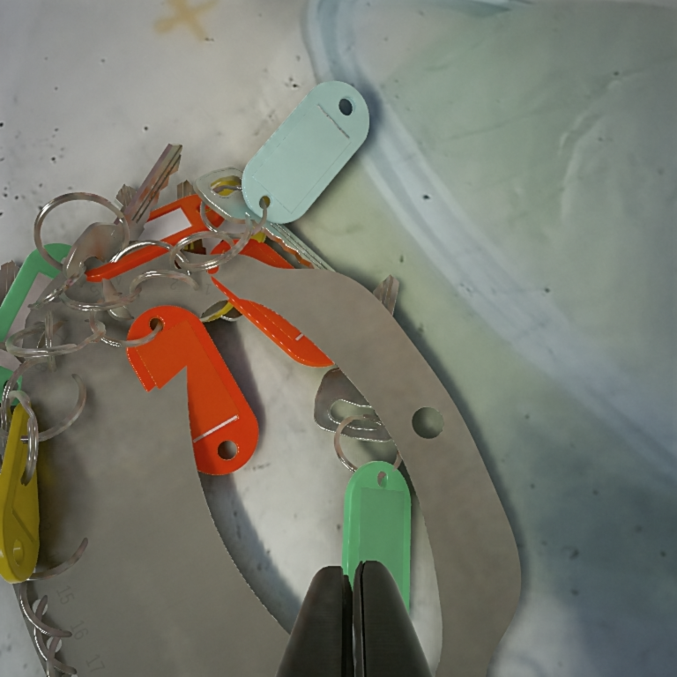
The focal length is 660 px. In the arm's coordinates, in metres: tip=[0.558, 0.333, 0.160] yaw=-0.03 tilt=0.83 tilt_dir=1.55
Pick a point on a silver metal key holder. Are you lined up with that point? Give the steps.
Silver metal key holder: pixel (114, 531)
Where the gripper would land if it went straight down: (355, 577)
Error right in the picture ≈ -0.061 m
Error up in the picture ≈ 0.011 m
Picture right, in the arm's axes = (cos(yaw), sin(yaw)) = (cos(-0.03), sin(-0.03)) = (1.000, -0.030)
Picture up, in the arm's axes = (-sin(yaw), cos(yaw)) = (0.030, 1.000)
Move = error right * picture right + error up * picture up = -0.061 * (1.000, -0.030) + 0.011 * (0.030, 1.000) = (-0.061, 0.013) m
New position = tip + move = (0.558, 0.333) + (-0.061, 0.013) = (0.497, 0.346) m
Length of the move = sqrt((-0.061)^2 + 0.013^2) = 0.062 m
Lined up (within 0.02 m)? 0.062 >= 0.02, so no
